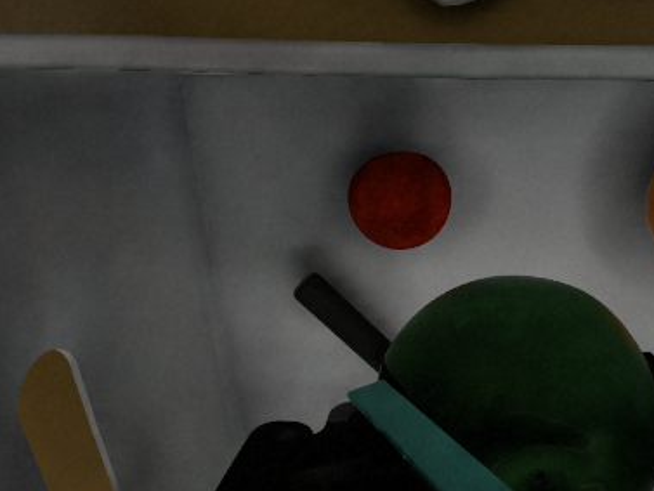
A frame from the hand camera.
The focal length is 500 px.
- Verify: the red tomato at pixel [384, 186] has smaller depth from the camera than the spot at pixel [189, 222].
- yes
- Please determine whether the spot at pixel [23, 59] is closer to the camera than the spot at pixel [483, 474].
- no
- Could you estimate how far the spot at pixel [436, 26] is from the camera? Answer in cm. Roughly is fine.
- 24 centimetres
